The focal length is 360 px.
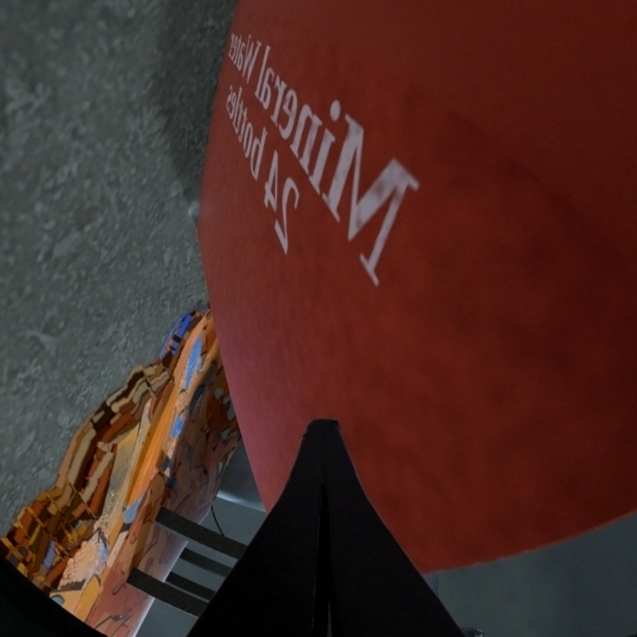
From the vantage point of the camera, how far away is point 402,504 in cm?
7.7

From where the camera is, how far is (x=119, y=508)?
0.336 metres

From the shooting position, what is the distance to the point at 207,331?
52.7 centimetres

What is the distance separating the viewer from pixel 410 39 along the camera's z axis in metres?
0.057

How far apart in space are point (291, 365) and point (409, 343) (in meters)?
0.069

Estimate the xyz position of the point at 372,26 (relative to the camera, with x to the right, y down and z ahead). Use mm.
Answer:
(13, -72, 66)

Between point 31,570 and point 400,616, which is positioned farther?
point 31,570

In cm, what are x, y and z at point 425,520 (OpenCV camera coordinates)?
(2.4, 4.6, 6.9)

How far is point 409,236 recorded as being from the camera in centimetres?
6.8

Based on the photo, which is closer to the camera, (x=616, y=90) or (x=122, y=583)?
(x=616, y=90)

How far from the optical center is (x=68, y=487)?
0.844 ft

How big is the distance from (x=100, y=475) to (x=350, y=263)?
351mm

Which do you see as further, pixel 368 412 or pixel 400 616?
pixel 368 412

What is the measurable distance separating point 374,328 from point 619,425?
57 millimetres

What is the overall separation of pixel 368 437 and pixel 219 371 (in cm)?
61.9

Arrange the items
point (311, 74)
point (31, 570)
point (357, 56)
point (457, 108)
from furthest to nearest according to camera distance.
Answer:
point (31, 570), point (311, 74), point (357, 56), point (457, 108)

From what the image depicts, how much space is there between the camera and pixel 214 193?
0.257m

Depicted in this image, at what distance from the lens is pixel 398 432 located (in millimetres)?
77

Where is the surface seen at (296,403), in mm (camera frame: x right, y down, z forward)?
(-8, 32, 132)

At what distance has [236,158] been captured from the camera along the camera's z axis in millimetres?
188

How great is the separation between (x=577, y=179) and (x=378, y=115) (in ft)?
0.164

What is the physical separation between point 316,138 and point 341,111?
16 millimetres

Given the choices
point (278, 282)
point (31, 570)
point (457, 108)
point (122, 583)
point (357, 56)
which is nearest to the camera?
point (457, 108)
